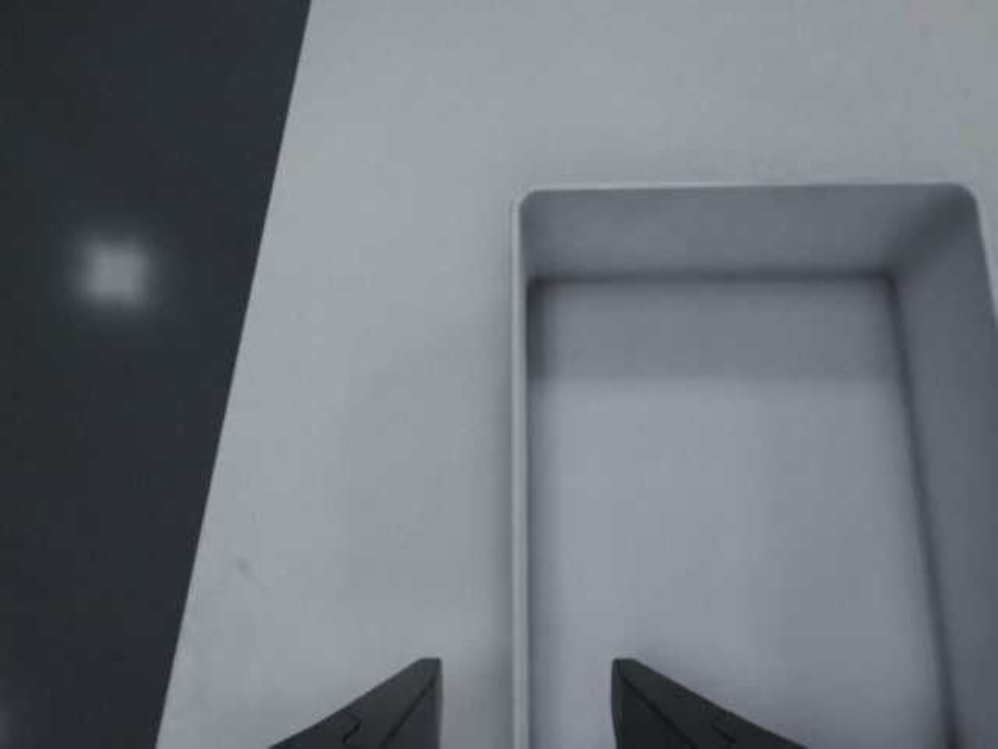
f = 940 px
<question>fingertips to the point at (744,122), forward component along the approach axis only in inches?</question>
<answer>5.4 in</answer>
<question>how much further does the gripper need to advance to be level with the point at (934,397)
Measure in inches.</question>
<answer>2.7 in</answer>
<question>how far ahead along the gripper direction is the point at (264,412)
Measure in inches.</question>
<answer>3.6 in</answer>
<question>What would it take, sideways and vertically, for the arm to point at the point at (264,412) in inches?</question>
<answer>left 2.7 in; up 0.8 in</answer>
<question>teleop check: sideways distance from claw to the point at (934,397) in inches?</question>
<answer>right 4.0 in</answer>
